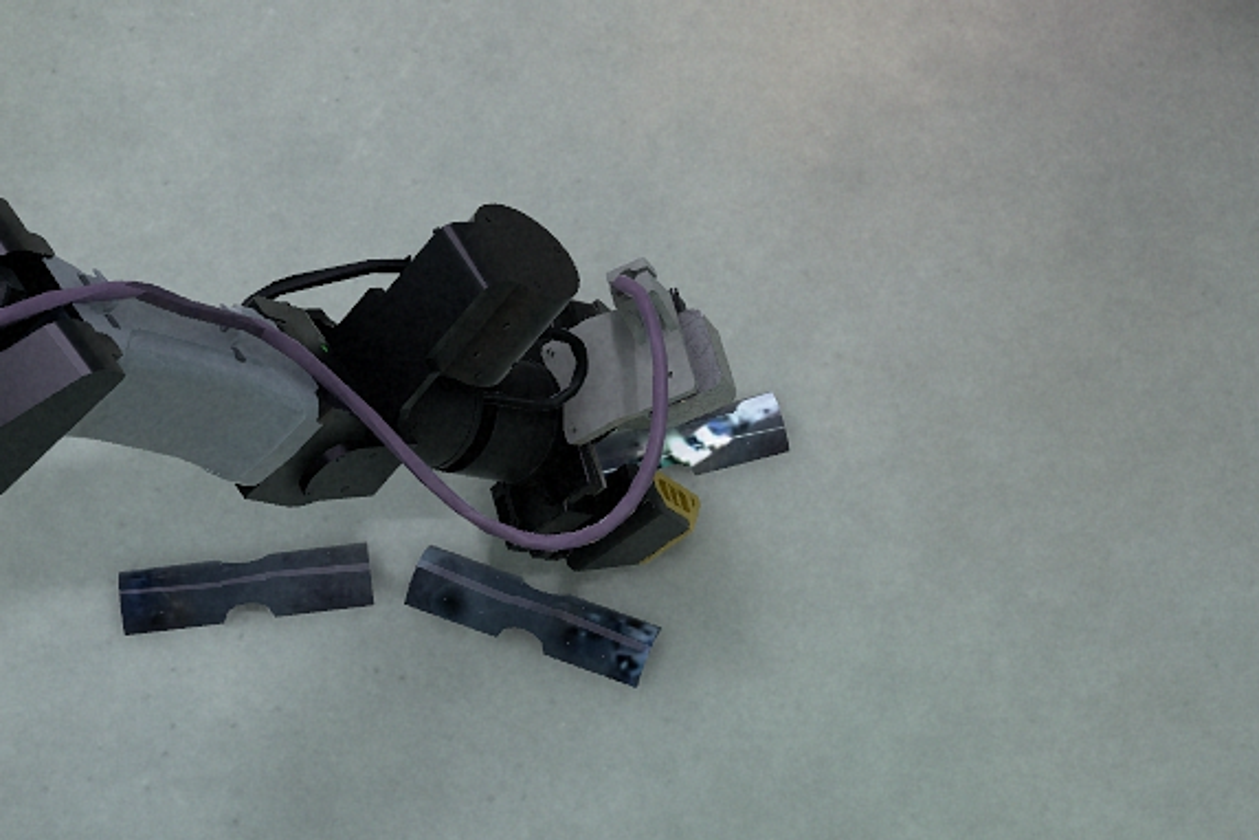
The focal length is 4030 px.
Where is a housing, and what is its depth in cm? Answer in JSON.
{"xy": [176, 590], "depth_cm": 189.2}
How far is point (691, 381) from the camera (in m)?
1.804
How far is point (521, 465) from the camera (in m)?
1.831
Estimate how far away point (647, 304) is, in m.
1.752
